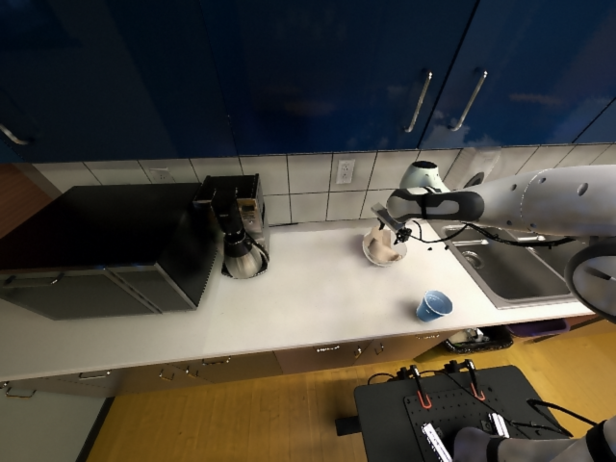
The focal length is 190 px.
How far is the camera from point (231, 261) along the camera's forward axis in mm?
773

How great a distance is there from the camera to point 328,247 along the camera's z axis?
3.251 ft

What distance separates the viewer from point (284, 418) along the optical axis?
1168mm

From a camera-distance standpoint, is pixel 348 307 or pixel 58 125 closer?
pixel 58 125

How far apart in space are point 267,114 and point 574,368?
8.207 ft

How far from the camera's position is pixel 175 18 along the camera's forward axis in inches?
11.44

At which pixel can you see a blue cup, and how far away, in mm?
(431,300), 734 mm

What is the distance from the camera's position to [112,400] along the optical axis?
1204mm

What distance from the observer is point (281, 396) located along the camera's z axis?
1.240 metres

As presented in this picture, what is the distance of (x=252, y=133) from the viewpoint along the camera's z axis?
41.3 cm

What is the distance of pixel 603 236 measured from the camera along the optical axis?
26.3 cm

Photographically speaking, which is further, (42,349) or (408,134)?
(42,349)

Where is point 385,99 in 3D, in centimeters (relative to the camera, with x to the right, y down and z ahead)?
(15.9, -27.0, 39.6)

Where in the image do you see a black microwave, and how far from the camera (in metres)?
(129, 235), 0.594 metres

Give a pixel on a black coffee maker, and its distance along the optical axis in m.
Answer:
(243, 192), 0.707 m

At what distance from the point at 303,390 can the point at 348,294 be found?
91.8 centimetres

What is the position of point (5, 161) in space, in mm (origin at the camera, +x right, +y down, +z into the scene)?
(-633, -146, 403)

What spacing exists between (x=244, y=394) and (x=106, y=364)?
0.905 metres

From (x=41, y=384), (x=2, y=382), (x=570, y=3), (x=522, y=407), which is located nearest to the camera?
(x=570, y=3)

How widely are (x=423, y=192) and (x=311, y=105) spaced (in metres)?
0.373
